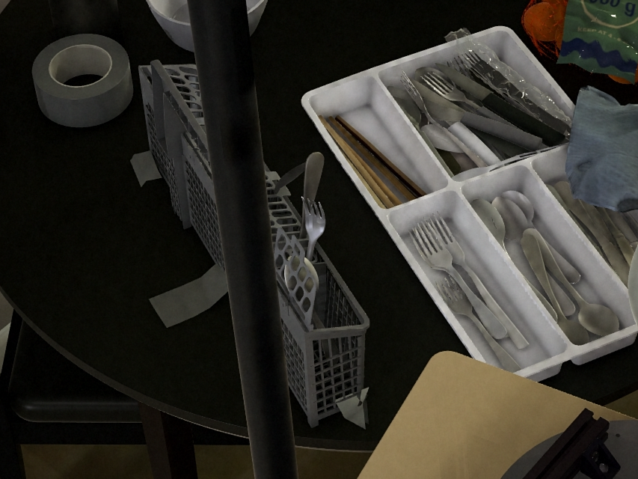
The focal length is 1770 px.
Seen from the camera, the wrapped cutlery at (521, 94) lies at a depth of 2.14 m.
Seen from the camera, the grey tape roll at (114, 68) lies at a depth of 2.19 m.
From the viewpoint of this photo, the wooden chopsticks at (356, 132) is 2.15 m away.
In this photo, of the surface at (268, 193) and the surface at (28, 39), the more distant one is the surface at (28, 39).
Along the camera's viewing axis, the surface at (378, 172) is 2.11 m out.
